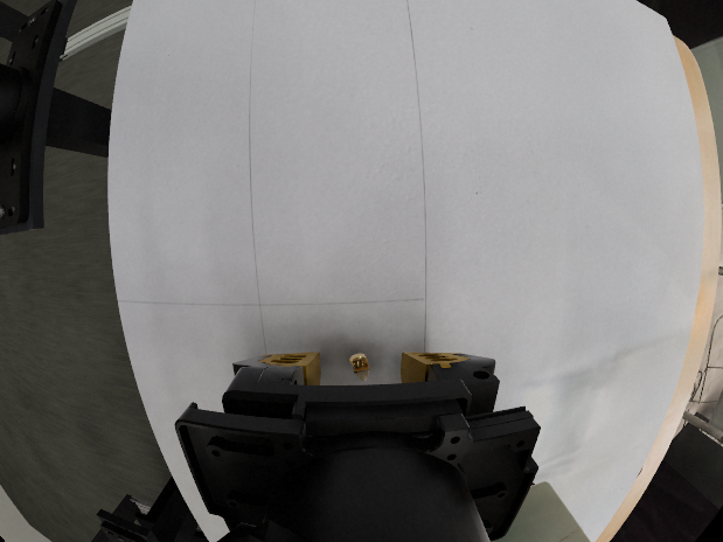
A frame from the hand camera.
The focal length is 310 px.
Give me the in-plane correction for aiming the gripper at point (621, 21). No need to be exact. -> The move is 23 cm right and 26 cm up.
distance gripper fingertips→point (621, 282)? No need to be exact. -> I'd put it at 19 cm.
